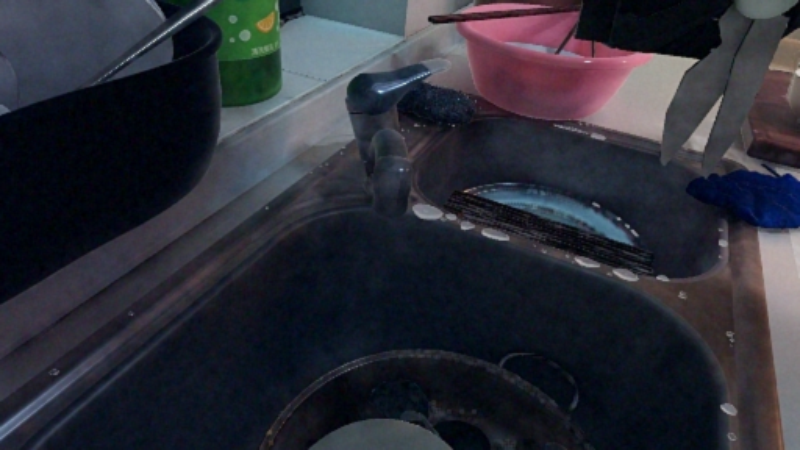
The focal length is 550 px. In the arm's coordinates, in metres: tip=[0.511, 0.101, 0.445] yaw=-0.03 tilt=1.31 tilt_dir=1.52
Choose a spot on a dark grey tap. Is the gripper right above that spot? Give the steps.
Dark grey tap: at (386, 194)
Where the gripper would land: below the picture
Gap right in the picture ≈ 0.001 m
Gap up in the picture ≈ 0.236 m
Picture right, in the arm's axes = (cos(yaw), sin(yaw)) = (cos(-0.03), sin(-0.03)) = (1.000, -0.030)
Picture up, in the arm's axes = (-sin(yaw), cos(yaw)) = (0.030, 1.000)
Move = gap right × picture right + gap up × picture up = 0.001 × (1.000, -0.030) + 0.236 × (0.030, 1.000) = (0.008, 0.236) m
Target = tip + move = (0.511, 0.101) + (0.008, 0.236) = (0.519, 0.337) m
Length of the move = √(0.008² + 0.236²) = 0.236 m
Lined up (within 0.02 m)? 0.236 ≥ 0.02, so no
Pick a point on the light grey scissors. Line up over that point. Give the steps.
Light grey scissors: at (735, 77)
Where the gripper would land: below the picture
Gap right in the picture ≈ 0.140 m
Gap up in the picture ≈ 0.165 m
Picture right, in the arm's axes = (cos(yaw), sin(yaw)) = (cos(-0.03), sin(-0.03)) = (1.000, -0.030)
Picture up, in the arm's axes = (-sin(yaw), cos(yaw)) = (0.030, 1.000)
Move = gap right × picture right + gap up × picture up = 0.140 × (1.000, -0.030) + 0.165 × (0.030, 1.000) = (0.145, 0.161) m
Target = tip + move = (0.511, 0.101) + (0.145, 0.161) = (0.656, 0.262) m
Length of the move = √(0.145² + 0.161²) = 0.217 m
Already lined up (within 0.02 m)? 0.217 ≥ 0.02, so no
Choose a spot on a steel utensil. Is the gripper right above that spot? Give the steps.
Steel utensil: at (167, 30)
Where the gripper would land: below the picture
Gap right in the picture ≈ -0.170 m
Gap up in the picture ≈ 0.370 m
Picture right, in the arm's axes = (cos(yaw), sin(yaw)) = (cos(-0.03), sin(-0.03)) = (1.000, -0.030)
Picture up, in the arm's axes = (-sin(yaw), cos(yaw)) = (0.030, 1.000)
Move = gap right × picture right + gap up × picture up = -0.170 × (1.000, -0.030) + 0.370 × (0.030, 1.000) = (-0.159, 0.375) m
Target = tip + move = (0.511, 0.101) + (-0.159, 0.375) = (0.352, 0.476) m
Length of the move = √((-0.159)² + 0.375²) = 0.407 m
Lined up (within 0.02 m)? 0.407 ≥ 0.02, so no
